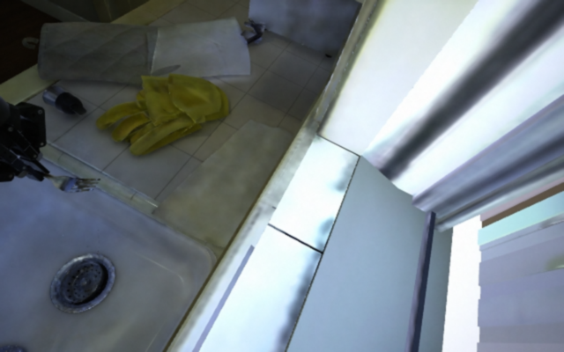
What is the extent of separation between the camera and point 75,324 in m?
0.495

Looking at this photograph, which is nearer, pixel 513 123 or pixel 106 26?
pixel 513 123

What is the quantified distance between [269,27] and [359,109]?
65.6cm

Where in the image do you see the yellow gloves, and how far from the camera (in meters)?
(165,106), 0.505 meters

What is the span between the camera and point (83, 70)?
1.751ft

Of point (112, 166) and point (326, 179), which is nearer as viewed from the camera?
point (326, 179)

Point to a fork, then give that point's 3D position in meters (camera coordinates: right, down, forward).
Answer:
(76, 187), at (-0.315, 0.017, 0.402)

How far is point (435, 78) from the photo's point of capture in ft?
0.555

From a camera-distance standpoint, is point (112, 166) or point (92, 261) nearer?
point (112, 166)

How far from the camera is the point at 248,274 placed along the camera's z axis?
170 mm

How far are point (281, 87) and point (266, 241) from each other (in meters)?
0.555

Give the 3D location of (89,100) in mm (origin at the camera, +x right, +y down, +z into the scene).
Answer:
(-392, -153, 534)

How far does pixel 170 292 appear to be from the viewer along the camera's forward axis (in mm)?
547

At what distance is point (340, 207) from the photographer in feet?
0.689

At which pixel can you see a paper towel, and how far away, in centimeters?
[196, 57], 63.7 centimeters

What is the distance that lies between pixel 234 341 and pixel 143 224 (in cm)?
41.2

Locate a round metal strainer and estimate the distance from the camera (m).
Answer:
(88, 285), 0.542 m

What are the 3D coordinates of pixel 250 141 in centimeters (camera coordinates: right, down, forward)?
(-6.6, -7.4, 55.5)

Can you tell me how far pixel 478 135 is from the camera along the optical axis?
0.608 feet

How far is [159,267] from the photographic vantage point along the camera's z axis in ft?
1.864

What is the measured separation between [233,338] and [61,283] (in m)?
0.574
